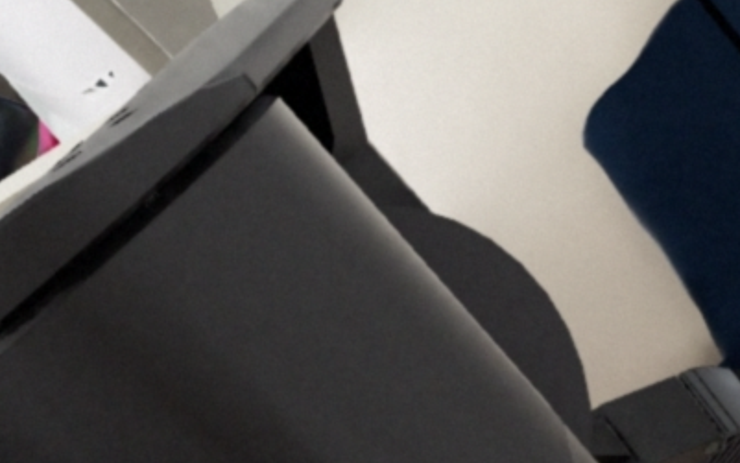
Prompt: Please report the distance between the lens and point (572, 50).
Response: 97.9 centimeters

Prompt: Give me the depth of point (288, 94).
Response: 48.1 centimeters

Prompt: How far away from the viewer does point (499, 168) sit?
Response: 97.0 centimeters

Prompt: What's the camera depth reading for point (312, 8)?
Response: 43.4 centimeters

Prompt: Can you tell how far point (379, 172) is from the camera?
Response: 48.9 centimeters

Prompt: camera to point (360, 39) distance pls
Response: 102.5 centimeters

